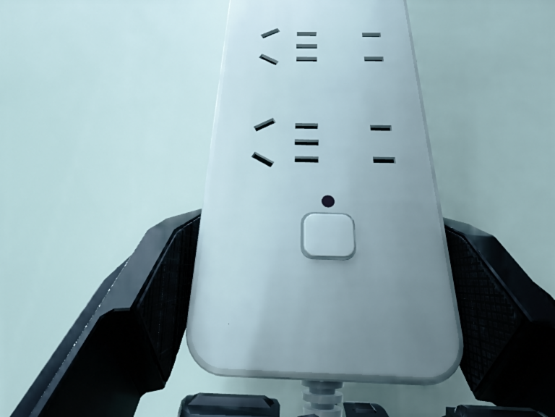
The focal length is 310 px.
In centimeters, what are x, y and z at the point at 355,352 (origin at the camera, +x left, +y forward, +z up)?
(-1.9, 7.3, -3.4)

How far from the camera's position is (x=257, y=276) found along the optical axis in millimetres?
80

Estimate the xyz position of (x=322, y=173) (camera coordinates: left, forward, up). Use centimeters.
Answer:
(-1.3, 9.1, 1.0)

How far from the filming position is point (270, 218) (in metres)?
0.09

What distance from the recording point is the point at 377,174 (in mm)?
90

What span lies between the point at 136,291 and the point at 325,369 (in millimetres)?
46

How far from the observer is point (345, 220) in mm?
84

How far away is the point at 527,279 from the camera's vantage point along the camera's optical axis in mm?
63

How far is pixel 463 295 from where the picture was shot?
75 mm

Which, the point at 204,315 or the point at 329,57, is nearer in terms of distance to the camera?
the point at 204,315

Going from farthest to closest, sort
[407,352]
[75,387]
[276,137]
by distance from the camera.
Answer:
[276,137] > [407,352] > [75,387]

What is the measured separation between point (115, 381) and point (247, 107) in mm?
81

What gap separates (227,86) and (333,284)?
0.07 m

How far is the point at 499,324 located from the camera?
62 mm

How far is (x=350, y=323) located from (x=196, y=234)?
0.05 metres

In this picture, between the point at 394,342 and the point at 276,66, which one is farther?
the point at 276,66

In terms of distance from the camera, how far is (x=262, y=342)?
0.07 meters
